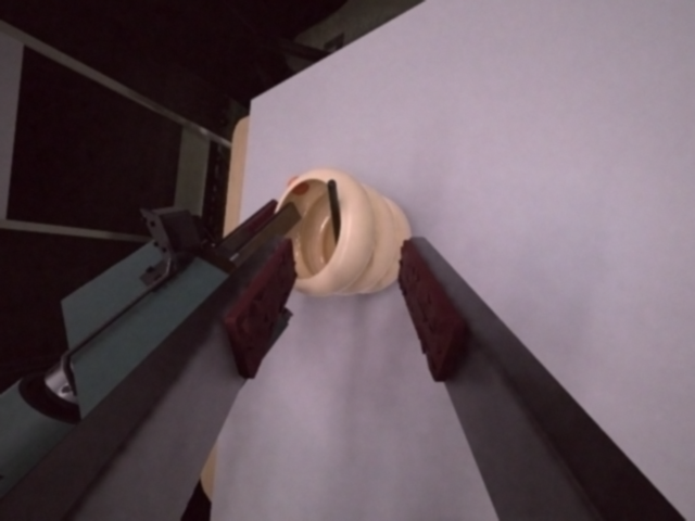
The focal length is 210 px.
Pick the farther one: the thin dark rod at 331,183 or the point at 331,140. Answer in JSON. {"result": "point at 331,140"}
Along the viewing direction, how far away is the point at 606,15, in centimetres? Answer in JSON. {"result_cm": 14.9}
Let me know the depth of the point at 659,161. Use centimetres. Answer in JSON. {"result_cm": 13.3}
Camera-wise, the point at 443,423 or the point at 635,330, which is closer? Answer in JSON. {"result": "point at 635,330"}
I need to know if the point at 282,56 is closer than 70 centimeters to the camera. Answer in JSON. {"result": false}
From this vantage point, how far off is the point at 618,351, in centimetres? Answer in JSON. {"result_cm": 13.7}
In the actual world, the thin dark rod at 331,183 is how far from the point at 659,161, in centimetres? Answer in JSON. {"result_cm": 20.4}
